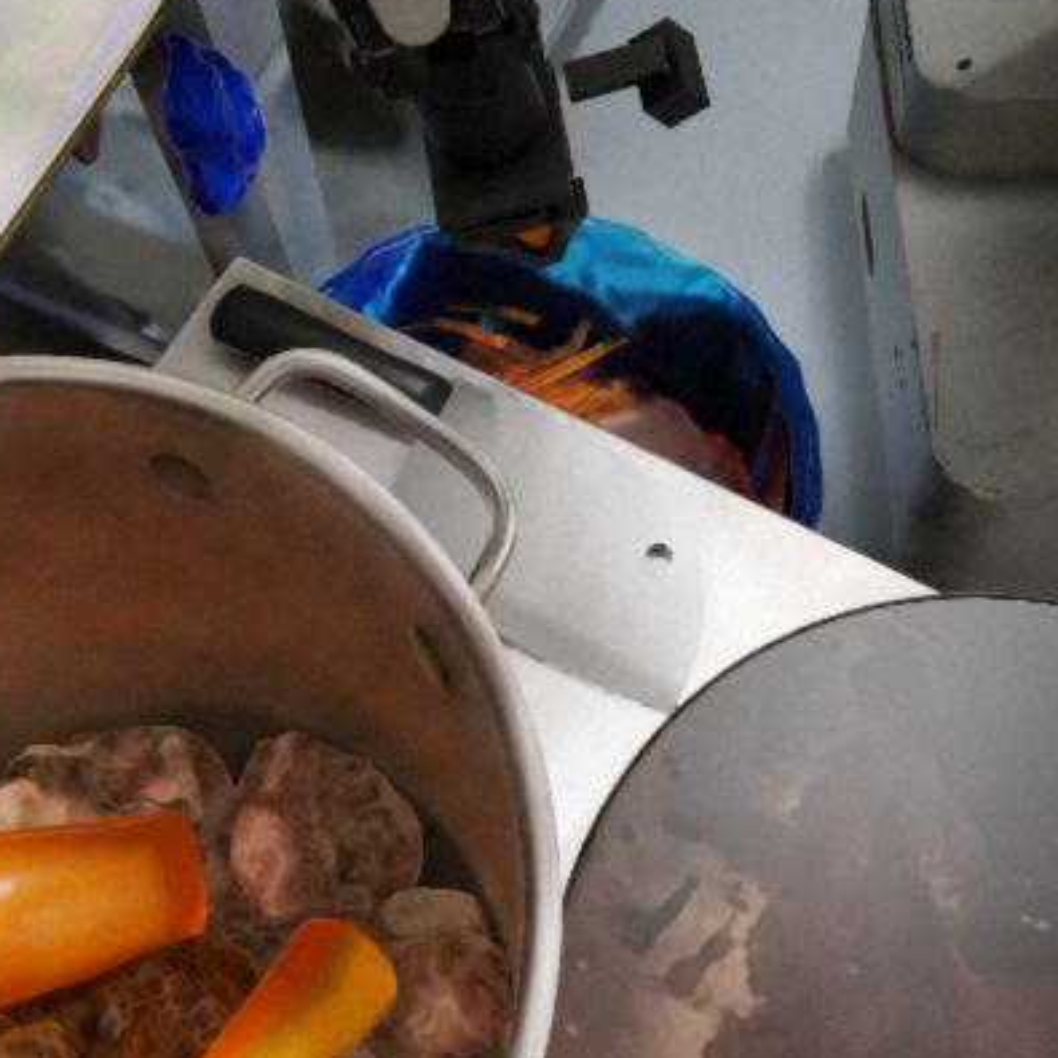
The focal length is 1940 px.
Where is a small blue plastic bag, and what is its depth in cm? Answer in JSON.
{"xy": [210, 116], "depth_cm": 109.2}
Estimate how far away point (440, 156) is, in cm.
92.7
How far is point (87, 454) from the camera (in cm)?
61.5
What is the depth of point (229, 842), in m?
0.763
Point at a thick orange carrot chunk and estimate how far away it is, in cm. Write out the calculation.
Pixel: (60, 920)
Opposite edges: (44, 825), (75, 982)
Span in the image = sqrt((75 - 44)^2 + (982 - 825)^2) = 160 px
Real span ≈ 5.5 cm
Depth = focal length * real span / span in the image = 1940 * 5.5 / 160 = 66.7 cm
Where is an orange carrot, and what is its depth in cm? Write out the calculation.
Pixel: (354, 984)
Opposite edges: (257, 986), (347, 1054)
Span in the image = sqrt((347 - 257)^2 + (1054 - 986)^2) = 113 px
Real span ≈ 4.0 cm
Depth = focal length * real span / span in the image = 1940 * 4.0 / 113 = 68.7 cm
